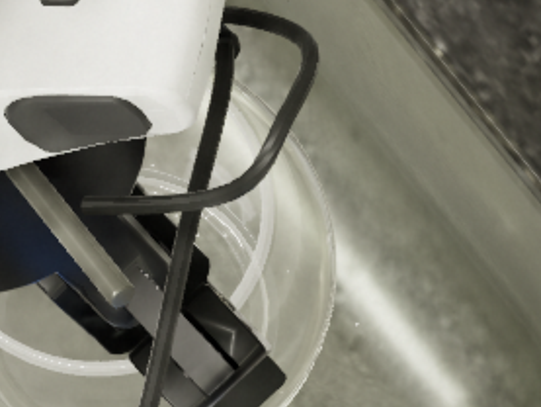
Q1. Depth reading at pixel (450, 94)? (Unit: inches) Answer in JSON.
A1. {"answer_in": 55}

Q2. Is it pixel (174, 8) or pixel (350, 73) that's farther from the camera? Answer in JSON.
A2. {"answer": "pixel (350, 73)"}

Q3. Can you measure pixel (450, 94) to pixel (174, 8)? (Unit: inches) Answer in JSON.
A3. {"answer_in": 10}

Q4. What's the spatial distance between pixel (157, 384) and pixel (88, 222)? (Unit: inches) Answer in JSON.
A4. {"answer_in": 2}

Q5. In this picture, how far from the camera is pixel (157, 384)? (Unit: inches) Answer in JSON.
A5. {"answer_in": 47}

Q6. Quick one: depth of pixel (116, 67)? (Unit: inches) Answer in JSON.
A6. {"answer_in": 45}

